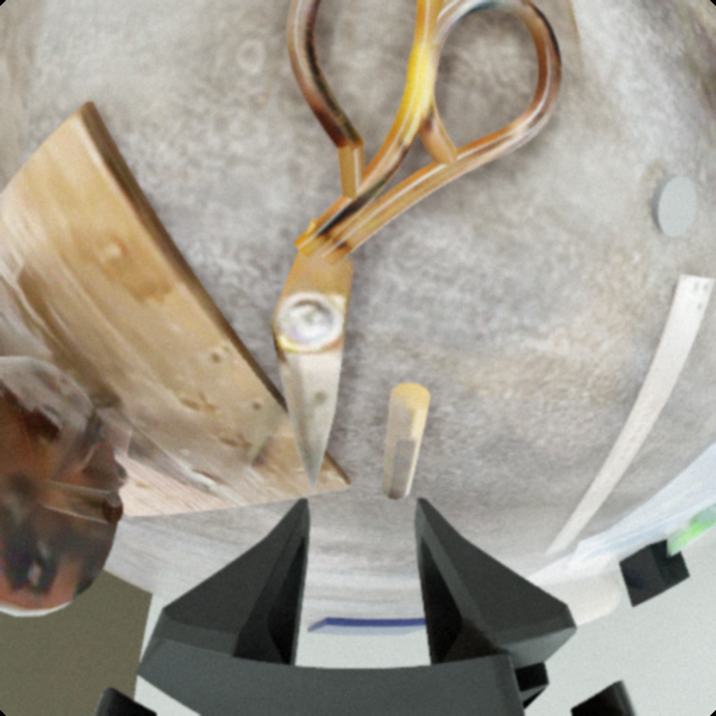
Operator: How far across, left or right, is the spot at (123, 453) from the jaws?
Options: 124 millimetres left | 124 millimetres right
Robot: 124 millimetres left
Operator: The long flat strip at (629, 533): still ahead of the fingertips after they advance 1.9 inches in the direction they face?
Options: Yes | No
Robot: Yes
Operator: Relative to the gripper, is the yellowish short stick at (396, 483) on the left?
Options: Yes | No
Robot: No
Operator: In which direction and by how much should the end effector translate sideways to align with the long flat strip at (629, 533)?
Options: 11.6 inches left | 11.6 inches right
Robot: 11.6 inches right
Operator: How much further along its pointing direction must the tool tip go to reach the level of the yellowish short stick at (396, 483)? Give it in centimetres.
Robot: 1.8 centimetres
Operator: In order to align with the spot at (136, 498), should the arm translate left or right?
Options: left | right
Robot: left
